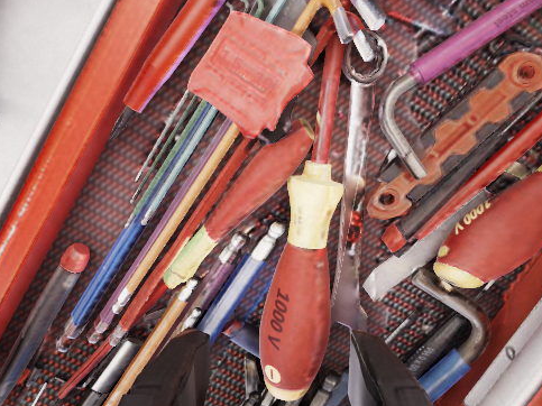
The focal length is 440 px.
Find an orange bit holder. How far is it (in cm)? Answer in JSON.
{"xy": [512, 89], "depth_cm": 20.6}
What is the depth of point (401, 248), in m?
0.222
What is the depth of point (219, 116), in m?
0.204
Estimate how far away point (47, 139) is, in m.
0.173
